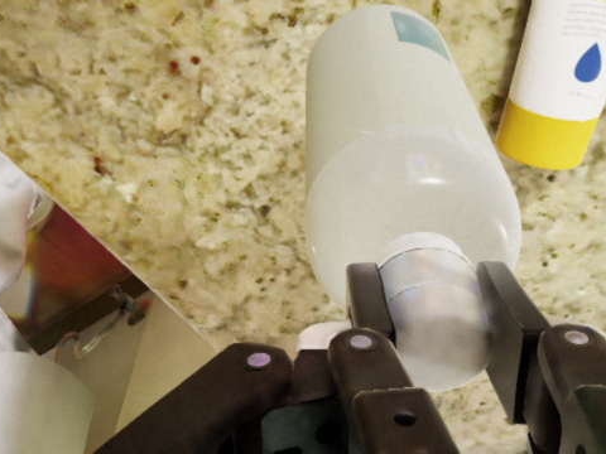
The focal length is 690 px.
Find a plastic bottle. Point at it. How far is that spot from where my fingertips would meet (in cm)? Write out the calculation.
Where the fingertips would meet: at (422, 295), depth ≈ 17.0 cm
Plastic bottle: at (393, 83), depth ≈ 20.1 cm
Forward = object depth - fingertip depth = 20.1 - 17.0 = 3.1 cm
Right of the fingertips ≈ -0.3 cm
Down from the fingertips ≈ -5.8 cm
Straight-line distance = √(forward² + right² + down²) = √(3.1² + (-0.3)² + (-5.8)²) = 6.6 cm
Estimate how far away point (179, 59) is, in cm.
33.7
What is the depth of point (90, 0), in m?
0.32
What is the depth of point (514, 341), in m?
0.14
